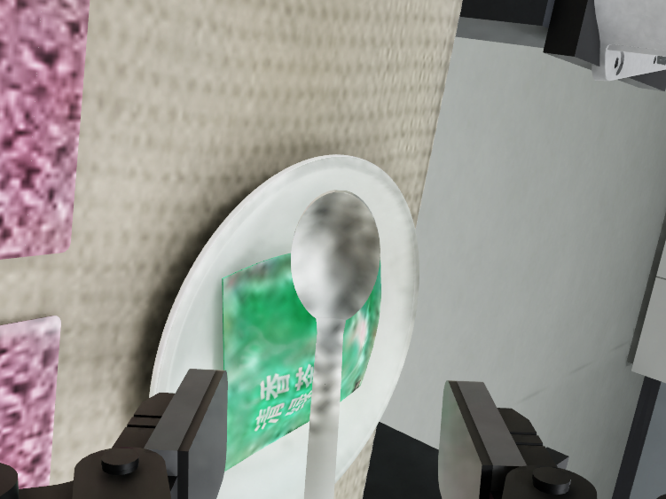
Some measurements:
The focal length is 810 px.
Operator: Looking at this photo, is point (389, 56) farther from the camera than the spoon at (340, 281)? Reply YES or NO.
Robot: YES
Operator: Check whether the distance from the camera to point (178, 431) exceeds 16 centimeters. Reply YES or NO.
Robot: NO
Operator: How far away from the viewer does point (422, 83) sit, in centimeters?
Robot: 41.8 centimeters
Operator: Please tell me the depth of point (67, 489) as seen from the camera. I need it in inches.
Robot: 4.4 inches
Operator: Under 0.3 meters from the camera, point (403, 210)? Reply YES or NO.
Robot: NO
